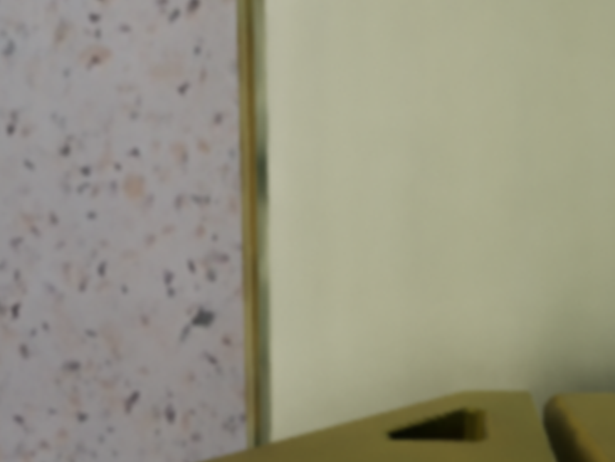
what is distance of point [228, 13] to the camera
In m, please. 0.184 m
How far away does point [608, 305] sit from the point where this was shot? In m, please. 0.078 m
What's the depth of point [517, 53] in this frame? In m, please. 0.077 m
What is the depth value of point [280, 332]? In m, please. 0.085 m
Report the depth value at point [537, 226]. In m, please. 0.079 m
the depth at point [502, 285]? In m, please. 0.080 m
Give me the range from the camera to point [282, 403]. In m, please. 0.086 m
